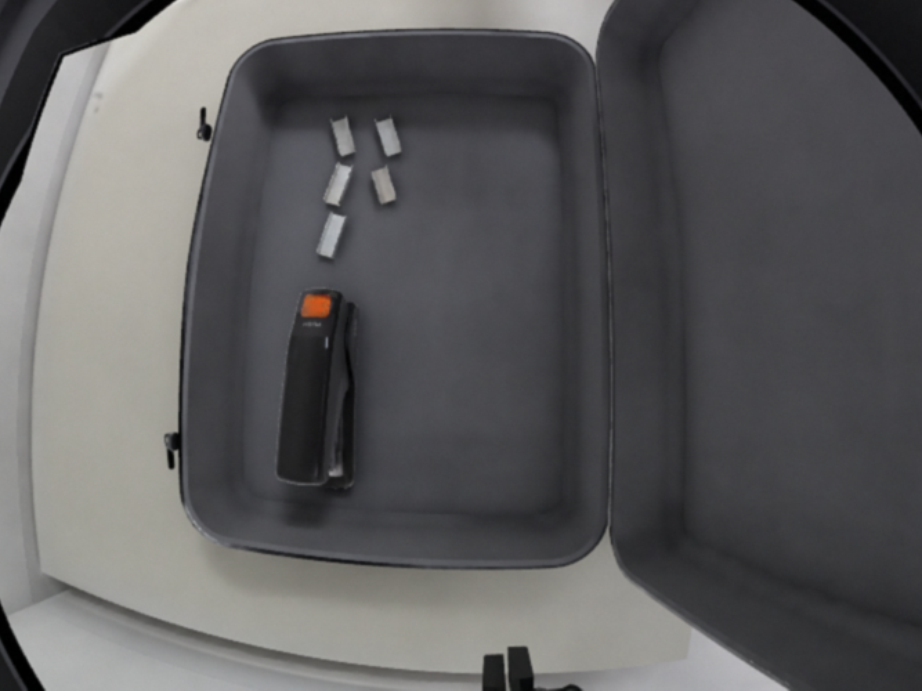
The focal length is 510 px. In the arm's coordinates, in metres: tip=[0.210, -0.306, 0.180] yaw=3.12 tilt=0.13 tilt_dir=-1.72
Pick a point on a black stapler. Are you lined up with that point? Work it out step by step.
Black stapler: at (310, 387)
Where the gripper would land: (494, 563)
Offset right in the image ≈ -0.101 m
Offset up in the image ≈ 0.107 m
Image right, in the arm's axes = (cos(yaw), sin(yaw)) = (cos(3.12), sin(3.12)) = (-1.000, 0.022)
Image up, in the arm's axes = (-sin(yaw), cos(yaw)) = (-0.022, -1.000)
Move = offset right * image right + offset up * image up = -0.101 * (-1.000, 0.022) + 0.107 * (-0.022, -1.000) = (0.099, -0.109) m
New position = tip + move = (0.210, -0.306) + (0.099, -0.109) = (0.309, -0.415) m
Length of the move = sqrt(0.099^2 + (-0.109)^2) = 0.147 m
Lined up (within 0.02 m)? 0.147 >= 0.02, so no
